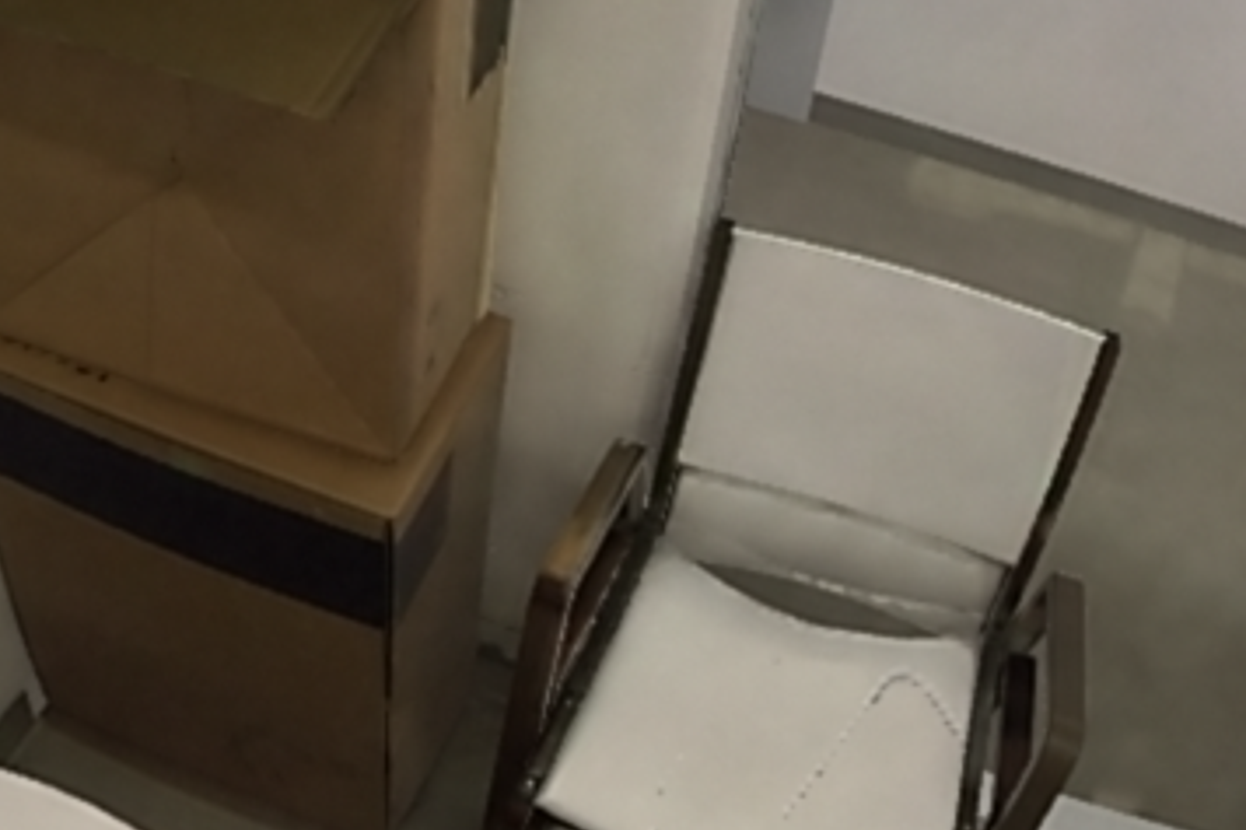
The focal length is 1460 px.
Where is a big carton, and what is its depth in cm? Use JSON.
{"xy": [211, 572], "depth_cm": 155.8}
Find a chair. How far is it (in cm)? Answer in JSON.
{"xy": [677, 670], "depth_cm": 152.0}
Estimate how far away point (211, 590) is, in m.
1.583
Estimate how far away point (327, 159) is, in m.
1.240
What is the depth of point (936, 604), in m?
1.682
